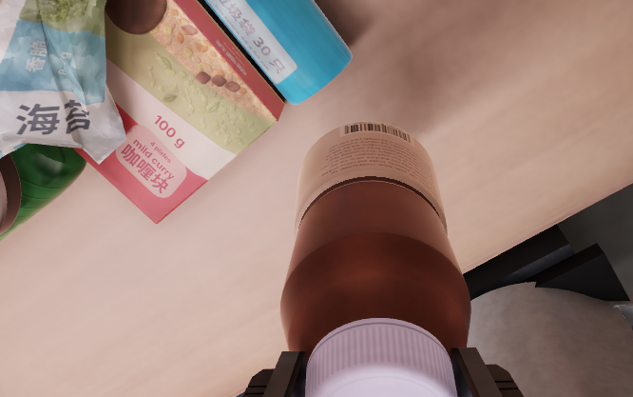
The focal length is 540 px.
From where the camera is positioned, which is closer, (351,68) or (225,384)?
(351,68)

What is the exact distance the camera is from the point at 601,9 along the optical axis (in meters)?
0.283

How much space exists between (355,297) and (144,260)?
259mm

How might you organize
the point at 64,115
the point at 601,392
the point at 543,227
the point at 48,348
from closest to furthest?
1. the point at 64,115
2. the point at 601,392
3. the point at 543,227
4. the point at 48,348

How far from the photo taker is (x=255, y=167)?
0.338 metres

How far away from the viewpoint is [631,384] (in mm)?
290

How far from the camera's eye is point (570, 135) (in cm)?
31.4

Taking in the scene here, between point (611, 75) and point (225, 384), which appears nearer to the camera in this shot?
point (611, 75)

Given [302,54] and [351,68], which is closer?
[302,54]

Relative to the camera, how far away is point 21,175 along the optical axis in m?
0.286

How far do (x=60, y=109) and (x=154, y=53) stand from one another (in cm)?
5.3

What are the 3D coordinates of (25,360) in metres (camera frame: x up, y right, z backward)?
(-0.124, -0.221, -0.422)

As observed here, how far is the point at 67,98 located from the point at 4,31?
0.119 feet

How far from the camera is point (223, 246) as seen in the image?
36.4cm

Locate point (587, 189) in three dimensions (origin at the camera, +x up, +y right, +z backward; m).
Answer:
(0.005, 0.170, -0.328)

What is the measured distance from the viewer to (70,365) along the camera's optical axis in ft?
1.381

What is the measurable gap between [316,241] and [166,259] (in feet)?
0.744

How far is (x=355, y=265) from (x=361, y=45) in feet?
0.593

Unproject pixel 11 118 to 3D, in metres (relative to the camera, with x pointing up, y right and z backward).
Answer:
(0.035, -0.133, -0.248)

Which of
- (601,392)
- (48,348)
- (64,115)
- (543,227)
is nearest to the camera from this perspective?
(64,115)

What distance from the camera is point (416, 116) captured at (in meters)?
0.316

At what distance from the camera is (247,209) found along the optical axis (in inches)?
13.82

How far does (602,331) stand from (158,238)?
0.291m
